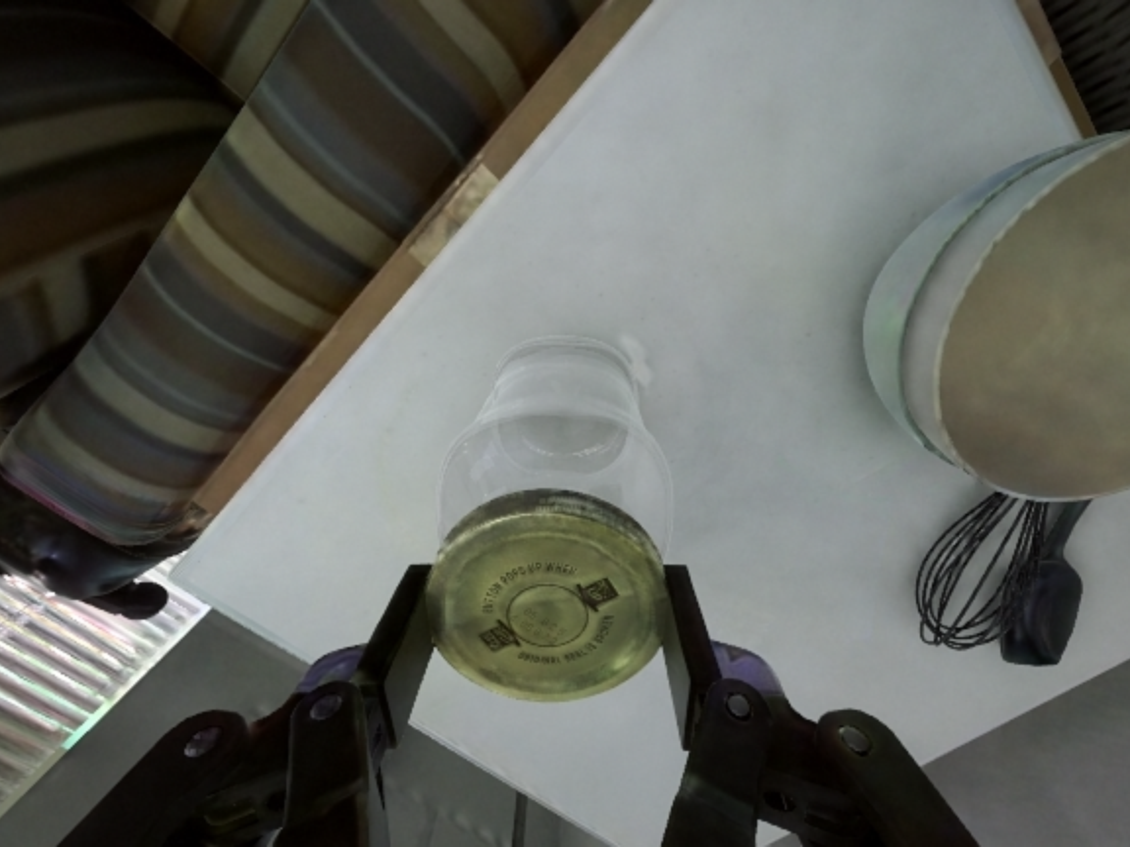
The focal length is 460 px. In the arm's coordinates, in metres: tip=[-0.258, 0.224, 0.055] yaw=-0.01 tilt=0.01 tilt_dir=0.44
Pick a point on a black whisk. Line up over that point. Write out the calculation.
Black whisk: pixel (997, 497)
Where the gripper would land: (565, 406)
Gap right in the image ~ 0.280 m
Gap up in the image ~ -0.059 m
Image right, in the arm's axes = (cos(yaw), sin(yaw)) = (cos(-0.01), sin(-0.01)) = (1.000, -0.010)
Image up, in the arm's axes = (-sin(yaw), cos(yaw)) = (0.010, 1.000)
Move = gap right * image right + gap up * image up = 0.280 * (1.000, -0.010) + (-0.059) * (0.010, 1.000) = (0.279, -0.062) m
Goal = tip + move = (-0.258, 0.224) + (0.279, -0.062) = (0.021, 0.162) m
Distance to move = sqrt(0.279**2 + (-0.062)**2) = 0.286 m
Lined up before the move (within 0.02 m)? 0.286 >= 0.02, so no
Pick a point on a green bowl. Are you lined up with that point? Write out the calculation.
Green bowl: pixel (923, 246)
Where the gripper would land: (565, 406)
Gap right in the image ~ 0.157 m
Gap up in the image ~ 0.092 m
Image right, in the arm's axes = (cos(yaw), sin(yaw)) = (cos(-0.01), sin(-0.01)) = (1.000, -0.010)
Image up, in the arm's axes = (-sin(yaw), cos(yaw)) = (0.010, 1.000)
Move = gap right * image right + gap up * image up = 0.157 * (1.000, -0.010) + 0.092 * (0.010, 1.000) = (0.158, 0.090) m
Goal = tip + move = (-0.258, 0.224) + (0.158, 0.090) = (-0.100, 0.314) m
Distance to move = sqrt(0.158**2 + 0.090**2) = 0.182 m
Lined up (within 0.02 m)? 0.182 >= 0.02, so no
